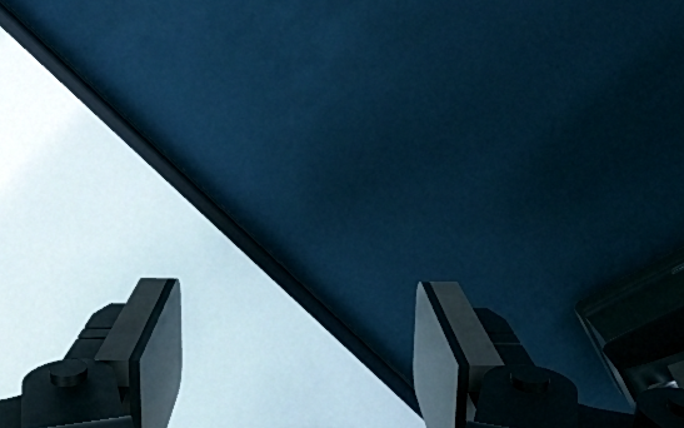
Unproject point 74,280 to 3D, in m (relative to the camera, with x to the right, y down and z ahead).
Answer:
(-0.067, 0.017, 0.207)

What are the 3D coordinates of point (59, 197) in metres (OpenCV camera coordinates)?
(-0.070, -0.004, 0.201)

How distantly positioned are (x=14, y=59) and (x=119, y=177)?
37 millimetres

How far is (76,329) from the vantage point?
21.0 centimetres

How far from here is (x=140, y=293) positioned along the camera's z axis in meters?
0.142

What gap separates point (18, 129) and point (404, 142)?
9.4cm

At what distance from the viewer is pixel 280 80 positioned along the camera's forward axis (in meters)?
0.201

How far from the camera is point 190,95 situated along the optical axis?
20.1cm

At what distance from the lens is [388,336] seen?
0.221 m

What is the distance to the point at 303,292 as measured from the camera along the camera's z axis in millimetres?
210

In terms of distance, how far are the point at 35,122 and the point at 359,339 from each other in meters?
0.097

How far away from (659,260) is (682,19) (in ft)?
0.194

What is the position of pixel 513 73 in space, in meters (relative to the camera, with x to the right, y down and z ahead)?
(0.041, -0.034, 0.204)

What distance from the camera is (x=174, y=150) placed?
0.672ft

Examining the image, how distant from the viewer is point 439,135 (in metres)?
0.207

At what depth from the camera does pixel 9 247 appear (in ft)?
0.668
